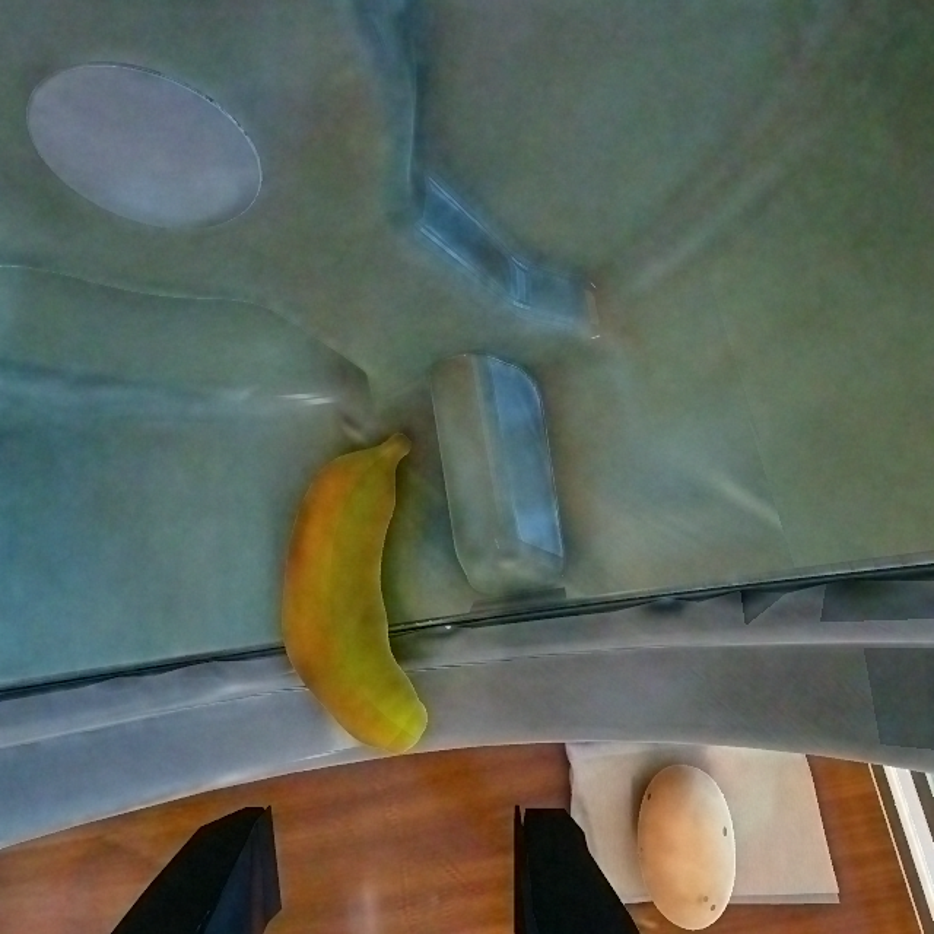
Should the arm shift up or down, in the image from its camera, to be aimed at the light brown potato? Go down to aim at the light brown potato.
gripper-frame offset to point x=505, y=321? It needs 2.6 cm to the right, 11.6 cm up and 3.6 cm forward.
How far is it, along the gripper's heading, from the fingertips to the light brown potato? About 8.7 cm along the axis.
